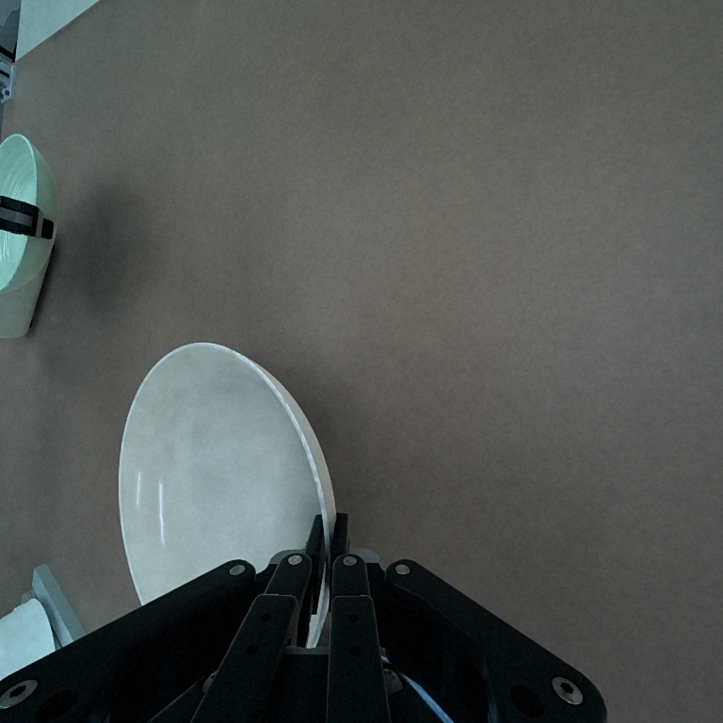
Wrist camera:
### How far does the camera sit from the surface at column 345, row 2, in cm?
22.8 cm.

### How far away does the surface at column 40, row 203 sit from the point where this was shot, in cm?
32.1 cm.

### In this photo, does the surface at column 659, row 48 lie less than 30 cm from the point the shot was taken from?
Yes.

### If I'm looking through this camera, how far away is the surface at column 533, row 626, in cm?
16.1 cm.

